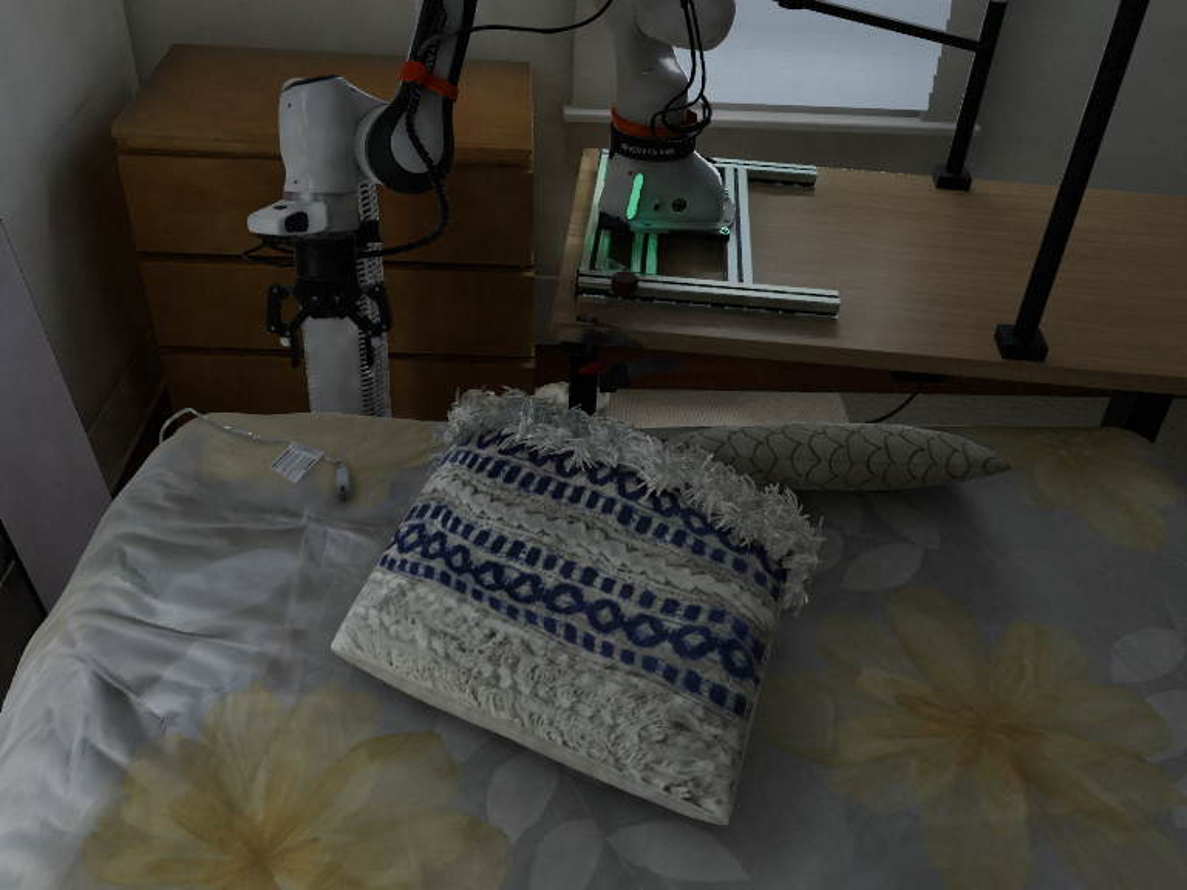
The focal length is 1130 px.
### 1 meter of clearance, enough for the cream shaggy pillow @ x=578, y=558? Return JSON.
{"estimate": true}

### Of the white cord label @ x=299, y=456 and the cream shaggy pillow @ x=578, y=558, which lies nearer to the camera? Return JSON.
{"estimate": "cream shaggy pillow"}

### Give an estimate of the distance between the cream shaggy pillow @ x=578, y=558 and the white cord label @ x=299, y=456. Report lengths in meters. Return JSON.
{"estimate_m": 0.51}

